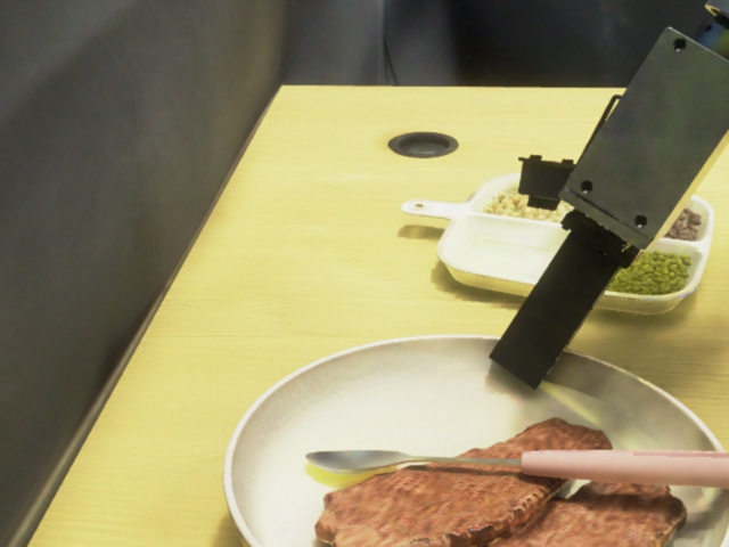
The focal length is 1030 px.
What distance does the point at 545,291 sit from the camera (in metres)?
0.51

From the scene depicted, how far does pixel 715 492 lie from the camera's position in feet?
1.42

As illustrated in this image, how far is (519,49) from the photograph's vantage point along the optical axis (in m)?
1.34

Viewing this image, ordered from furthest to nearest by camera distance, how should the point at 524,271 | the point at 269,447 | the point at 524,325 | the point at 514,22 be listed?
the point at 514,22 → the point at 524,271 → the point at 524,325 → the point at 269,447

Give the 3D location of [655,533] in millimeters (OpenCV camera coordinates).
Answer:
(117, 105, 417)

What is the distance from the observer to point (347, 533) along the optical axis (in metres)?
0.41

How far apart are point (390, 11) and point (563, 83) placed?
0.815 ft

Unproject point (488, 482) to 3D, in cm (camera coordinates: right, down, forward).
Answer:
(5.3, 8.9, 44.2)

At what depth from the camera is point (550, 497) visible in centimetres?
44.3

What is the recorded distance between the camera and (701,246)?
2.172 feet

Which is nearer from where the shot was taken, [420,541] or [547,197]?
[420,541]

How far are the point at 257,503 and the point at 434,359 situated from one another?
5.24 inches

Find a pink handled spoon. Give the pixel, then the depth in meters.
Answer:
(613,468), 0.424 meters

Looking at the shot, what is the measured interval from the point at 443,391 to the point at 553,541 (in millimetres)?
129

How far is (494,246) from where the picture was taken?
27.91 inches

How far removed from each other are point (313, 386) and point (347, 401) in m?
0.02

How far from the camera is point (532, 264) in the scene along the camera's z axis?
685 millimetres

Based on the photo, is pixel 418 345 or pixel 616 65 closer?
pixel 418 345
